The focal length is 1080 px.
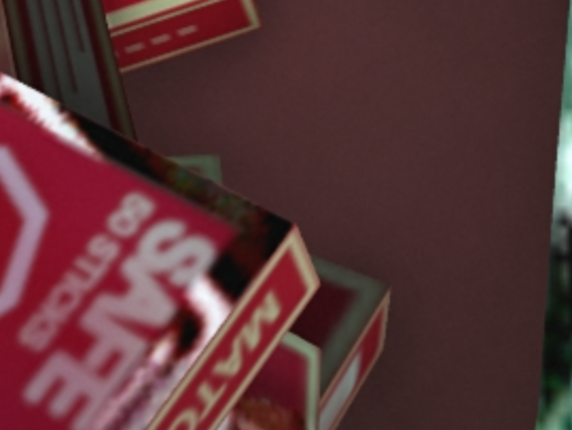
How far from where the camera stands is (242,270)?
13.8cm

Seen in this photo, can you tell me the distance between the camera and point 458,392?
0.199 meters

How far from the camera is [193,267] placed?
14.0 centimetres

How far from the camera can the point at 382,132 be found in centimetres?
21.7

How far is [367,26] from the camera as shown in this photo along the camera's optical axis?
223mm

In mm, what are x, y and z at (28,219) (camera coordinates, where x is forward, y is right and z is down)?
(150, -36, 1)

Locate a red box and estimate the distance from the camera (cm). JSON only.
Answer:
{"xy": [68, 390], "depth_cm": 13.5}

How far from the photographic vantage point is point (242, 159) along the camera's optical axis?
0.241 m

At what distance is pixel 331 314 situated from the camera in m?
0.193

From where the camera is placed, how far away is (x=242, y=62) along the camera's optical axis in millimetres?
245
